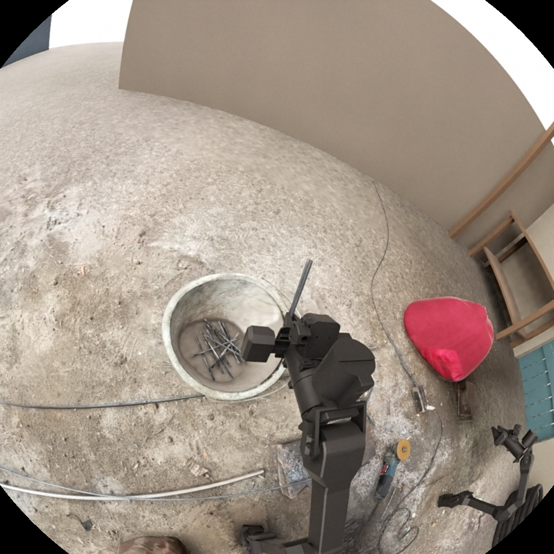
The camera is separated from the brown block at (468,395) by 0.921m.
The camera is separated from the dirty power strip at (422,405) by 0.811m.
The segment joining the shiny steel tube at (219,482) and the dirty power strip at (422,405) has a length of 0.868m.
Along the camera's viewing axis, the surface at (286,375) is 0.744m out.
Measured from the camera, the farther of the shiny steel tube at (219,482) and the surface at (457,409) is the surface at (457,409).
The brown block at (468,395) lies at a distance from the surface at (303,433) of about 1.343m.
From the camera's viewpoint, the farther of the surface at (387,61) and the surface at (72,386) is the surface at (387,61).
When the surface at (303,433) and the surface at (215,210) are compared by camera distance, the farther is the surface at (215,210).
